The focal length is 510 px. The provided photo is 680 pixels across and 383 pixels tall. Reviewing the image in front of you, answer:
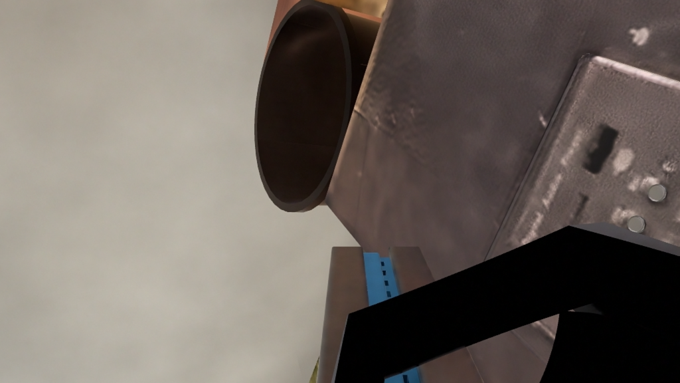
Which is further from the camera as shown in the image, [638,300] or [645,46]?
[645,46]

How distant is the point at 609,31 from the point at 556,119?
2.8 centimetres

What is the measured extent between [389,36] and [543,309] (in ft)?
0.762

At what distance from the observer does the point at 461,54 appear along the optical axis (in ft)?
0.642

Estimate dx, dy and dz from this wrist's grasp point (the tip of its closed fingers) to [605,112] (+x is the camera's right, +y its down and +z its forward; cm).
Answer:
(6.7, -4.4, 4.2)

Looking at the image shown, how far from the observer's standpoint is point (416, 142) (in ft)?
0.709

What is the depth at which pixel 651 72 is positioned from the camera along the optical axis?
0.443ft

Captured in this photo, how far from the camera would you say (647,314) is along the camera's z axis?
0.018 metres

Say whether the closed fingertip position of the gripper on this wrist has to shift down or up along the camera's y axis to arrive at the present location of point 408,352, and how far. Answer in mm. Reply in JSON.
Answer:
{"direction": "up", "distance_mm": 16}

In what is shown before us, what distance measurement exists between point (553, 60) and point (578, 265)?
160mm

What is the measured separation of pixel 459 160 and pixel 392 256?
109 millimetres

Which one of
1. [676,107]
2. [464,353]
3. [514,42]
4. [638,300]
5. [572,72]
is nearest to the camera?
[638,300]

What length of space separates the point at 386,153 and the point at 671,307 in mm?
217

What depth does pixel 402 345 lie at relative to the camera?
0.057ft

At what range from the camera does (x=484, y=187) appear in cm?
18.2

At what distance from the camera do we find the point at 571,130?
0.151 metres

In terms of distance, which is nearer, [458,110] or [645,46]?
[645,46]

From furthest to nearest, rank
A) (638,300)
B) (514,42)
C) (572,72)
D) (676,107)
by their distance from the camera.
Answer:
(514,42) → (572,72) → (676,107) → (638,300)

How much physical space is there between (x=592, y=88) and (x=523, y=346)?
0.082 meters

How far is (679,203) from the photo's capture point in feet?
0.410

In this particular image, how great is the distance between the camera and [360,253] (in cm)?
9.4

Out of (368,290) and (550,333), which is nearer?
(368,290)

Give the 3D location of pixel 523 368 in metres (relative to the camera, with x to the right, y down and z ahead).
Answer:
(0.059, 0.057, 0.165)

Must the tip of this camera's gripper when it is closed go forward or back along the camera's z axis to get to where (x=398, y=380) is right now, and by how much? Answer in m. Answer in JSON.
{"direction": "back", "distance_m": 0.041}

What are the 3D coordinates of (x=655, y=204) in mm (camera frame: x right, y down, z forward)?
(80, 3, 130)

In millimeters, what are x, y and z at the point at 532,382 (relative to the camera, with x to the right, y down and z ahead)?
(61, 60, 161)

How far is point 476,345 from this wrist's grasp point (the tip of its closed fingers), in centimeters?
9.8
